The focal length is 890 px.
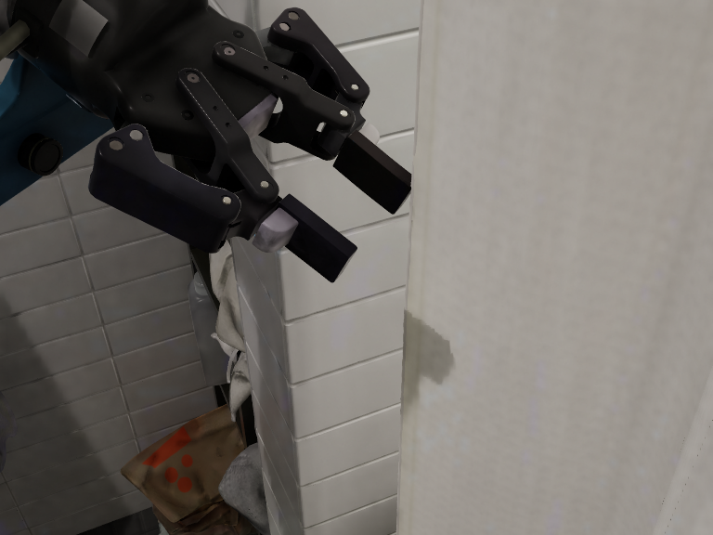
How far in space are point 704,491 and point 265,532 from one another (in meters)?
1.11

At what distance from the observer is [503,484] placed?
465 mm

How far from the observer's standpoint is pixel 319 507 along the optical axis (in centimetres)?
86.5

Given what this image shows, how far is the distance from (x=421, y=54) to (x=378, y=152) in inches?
2.29

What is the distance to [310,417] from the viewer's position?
0.77 metres

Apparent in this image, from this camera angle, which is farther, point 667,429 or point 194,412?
point 194,412

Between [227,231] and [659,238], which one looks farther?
[227,231]

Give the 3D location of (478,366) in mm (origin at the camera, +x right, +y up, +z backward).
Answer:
(58, -47, -421)

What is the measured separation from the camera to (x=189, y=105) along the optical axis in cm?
36.7

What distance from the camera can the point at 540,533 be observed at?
47.9 cm

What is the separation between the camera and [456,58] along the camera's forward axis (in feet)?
1.09

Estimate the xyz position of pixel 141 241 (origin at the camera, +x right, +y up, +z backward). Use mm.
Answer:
(-320, 39, -1325)

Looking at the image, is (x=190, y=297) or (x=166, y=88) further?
(x=190, y=297)

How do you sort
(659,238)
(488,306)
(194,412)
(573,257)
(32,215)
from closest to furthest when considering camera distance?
(659,238)
(573,257)
(488,306)
(32,215)
(194,412)

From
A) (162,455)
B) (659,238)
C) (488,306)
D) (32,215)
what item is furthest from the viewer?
(162,455)

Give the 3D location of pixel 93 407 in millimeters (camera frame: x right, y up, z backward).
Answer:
(-446, -237, -1506)

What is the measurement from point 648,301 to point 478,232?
73mm

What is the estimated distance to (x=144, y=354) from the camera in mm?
1476

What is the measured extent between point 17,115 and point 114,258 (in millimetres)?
934

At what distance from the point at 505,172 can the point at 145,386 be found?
4.194 ft

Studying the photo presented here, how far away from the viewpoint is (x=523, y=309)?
0.38 meters

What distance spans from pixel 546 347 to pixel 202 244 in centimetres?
15.5

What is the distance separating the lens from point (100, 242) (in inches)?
51.04
